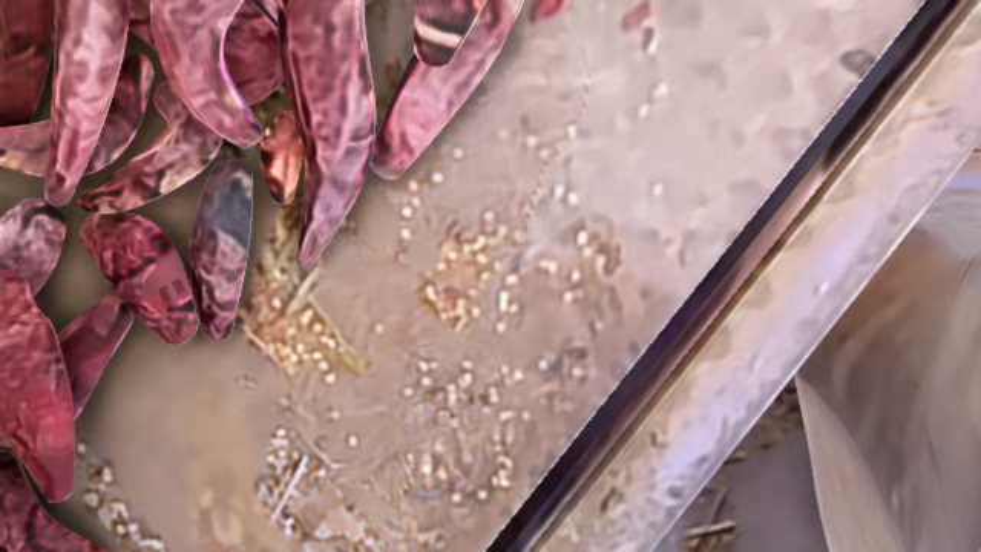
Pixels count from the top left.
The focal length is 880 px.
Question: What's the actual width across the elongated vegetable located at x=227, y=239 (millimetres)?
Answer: 23 millimetres.

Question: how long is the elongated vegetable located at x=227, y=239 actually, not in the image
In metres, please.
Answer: 0.068 metres.

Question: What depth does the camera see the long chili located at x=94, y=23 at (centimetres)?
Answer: 30.7 centimetres.

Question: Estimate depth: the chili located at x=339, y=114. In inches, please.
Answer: 12.5 inches.

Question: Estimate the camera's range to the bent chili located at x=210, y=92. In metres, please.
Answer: 0.312 metres.

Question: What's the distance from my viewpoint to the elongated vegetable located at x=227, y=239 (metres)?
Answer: 0.331 metres.

